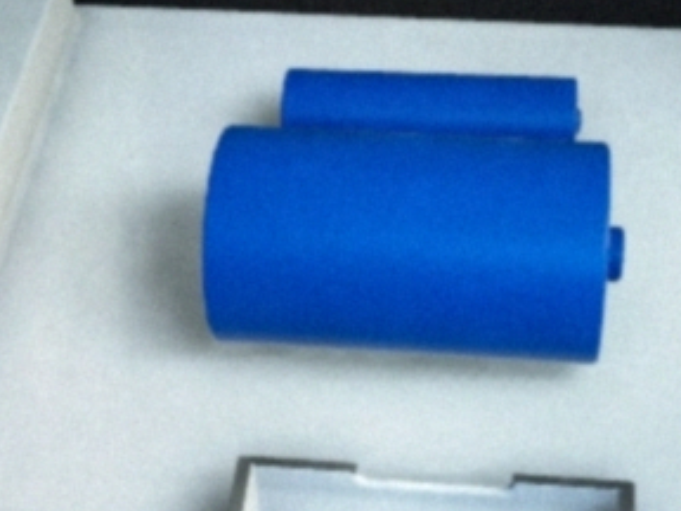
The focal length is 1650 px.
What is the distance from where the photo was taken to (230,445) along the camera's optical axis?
0.807 feet

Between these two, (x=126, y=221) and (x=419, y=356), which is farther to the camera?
(x=126, y=221)

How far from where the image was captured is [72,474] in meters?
0.244

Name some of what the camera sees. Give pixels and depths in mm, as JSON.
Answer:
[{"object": "large blue cylinder", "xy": [341, 268], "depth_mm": 234}]

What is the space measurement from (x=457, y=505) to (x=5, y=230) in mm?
95

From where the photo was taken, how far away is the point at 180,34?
310mm

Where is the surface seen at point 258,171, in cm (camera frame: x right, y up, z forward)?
(-1.2, 1.2, 23.8)

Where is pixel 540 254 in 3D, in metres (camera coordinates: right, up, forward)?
(0.028, 0.000, 0.230)

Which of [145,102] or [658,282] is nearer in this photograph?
[658,282]

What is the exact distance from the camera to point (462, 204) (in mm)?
233

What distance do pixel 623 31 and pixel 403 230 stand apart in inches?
3.64

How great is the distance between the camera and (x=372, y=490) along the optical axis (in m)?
0.229

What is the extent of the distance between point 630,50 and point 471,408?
8.7 centimetres

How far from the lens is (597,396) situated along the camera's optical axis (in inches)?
9.80

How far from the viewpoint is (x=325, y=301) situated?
237 millimetres

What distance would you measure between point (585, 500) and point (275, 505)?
4.3 centimetres

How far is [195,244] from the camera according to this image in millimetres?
274

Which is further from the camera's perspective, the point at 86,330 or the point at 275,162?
the point at 86,330
